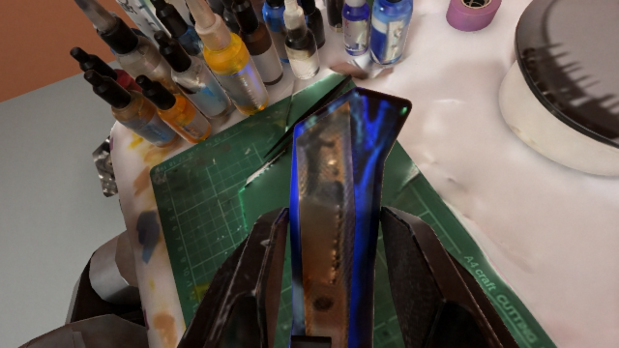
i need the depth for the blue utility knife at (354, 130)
95 mm
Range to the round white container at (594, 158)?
177 mm
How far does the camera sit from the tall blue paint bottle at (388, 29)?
224 mm
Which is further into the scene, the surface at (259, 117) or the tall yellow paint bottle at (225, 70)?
The surface at (259, 117)
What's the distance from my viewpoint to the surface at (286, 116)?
258 mm
